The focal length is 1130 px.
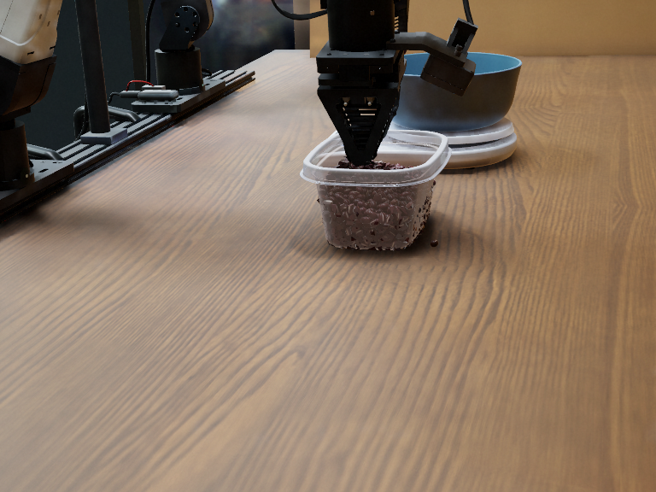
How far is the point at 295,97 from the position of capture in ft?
5.471

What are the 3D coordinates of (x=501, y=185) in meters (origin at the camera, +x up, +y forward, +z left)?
(0.062, 1.164, -0.179)

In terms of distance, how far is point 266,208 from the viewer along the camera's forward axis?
111.1cm

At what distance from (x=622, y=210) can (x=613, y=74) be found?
2.487 feet

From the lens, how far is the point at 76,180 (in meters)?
1.241

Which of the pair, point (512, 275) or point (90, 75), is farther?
point (90, 75)

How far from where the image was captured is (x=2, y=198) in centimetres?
106.9

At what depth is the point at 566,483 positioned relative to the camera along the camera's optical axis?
596mm

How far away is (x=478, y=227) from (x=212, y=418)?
1.387ft

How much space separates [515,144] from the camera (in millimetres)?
1257

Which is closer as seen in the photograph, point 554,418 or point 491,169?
point 554,418

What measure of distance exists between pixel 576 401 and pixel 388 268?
27.4cm

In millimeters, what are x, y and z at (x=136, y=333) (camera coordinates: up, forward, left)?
(-63, 815, 138)

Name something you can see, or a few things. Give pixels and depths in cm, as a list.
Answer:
- clear plastic container [360,196]: 95.2 cm

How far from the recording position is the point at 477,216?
1062 millimetres

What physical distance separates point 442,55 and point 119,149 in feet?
1.757

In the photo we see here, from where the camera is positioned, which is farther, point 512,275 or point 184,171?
point 184,171

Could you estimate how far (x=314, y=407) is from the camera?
0.690m
